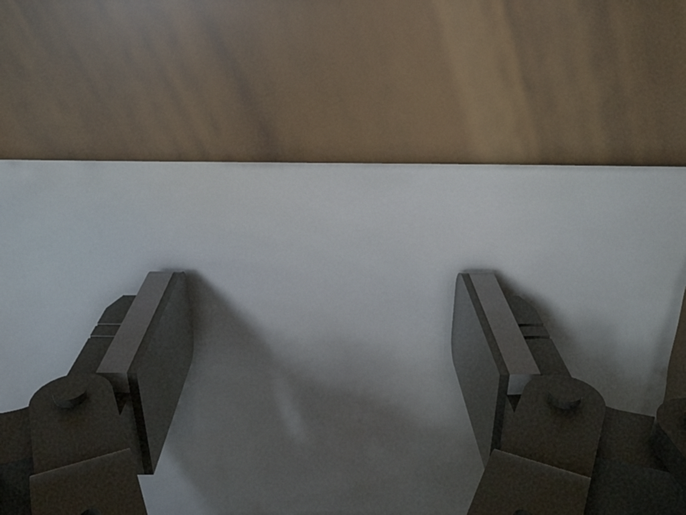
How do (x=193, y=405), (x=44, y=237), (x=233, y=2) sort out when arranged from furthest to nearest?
1. (x=193, y=405)
2. (x=44, y=237)
3. (x=233, y=2)

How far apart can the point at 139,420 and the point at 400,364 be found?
2.47 inches

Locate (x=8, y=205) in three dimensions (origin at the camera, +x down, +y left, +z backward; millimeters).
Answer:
(-10, 67, -141)

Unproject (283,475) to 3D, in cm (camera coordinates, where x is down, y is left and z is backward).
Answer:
(5.4, 1.5, -17.6)

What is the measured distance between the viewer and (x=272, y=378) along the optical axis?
0.162 metres

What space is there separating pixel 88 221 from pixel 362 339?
0.206 ft

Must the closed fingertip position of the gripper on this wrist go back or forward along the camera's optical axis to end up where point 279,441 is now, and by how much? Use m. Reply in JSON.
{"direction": "forward", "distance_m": 0.022}

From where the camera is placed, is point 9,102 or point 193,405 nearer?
point 9,102

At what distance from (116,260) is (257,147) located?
0.039 m

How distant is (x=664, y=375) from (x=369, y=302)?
0.228 feet

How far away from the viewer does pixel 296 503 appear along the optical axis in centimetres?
18.0

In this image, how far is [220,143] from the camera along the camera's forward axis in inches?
5.37

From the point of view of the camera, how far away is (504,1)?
0.123m

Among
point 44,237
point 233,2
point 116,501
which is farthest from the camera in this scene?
point 44,237

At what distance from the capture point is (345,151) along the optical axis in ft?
0.450

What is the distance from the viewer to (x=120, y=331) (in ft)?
0.408

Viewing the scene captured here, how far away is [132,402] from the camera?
0.382 feet

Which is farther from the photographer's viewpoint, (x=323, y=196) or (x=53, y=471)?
(x=323, y=196)

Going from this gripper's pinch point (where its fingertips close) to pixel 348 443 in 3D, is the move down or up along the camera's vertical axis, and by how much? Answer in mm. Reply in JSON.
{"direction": "down", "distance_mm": 33}

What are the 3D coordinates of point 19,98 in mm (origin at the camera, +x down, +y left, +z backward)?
(-30, 60, -133)

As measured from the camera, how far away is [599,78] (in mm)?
130

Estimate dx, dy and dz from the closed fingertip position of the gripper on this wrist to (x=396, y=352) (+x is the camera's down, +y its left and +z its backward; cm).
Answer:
(0.9, -1.6, -0.9)

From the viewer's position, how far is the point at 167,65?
12.9cm

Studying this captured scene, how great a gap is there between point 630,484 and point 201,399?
9.7 cm

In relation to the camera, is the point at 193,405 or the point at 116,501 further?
the point at 193,405

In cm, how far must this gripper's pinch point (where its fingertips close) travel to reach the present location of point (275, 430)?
3.7

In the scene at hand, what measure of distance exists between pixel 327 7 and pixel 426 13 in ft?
0.057
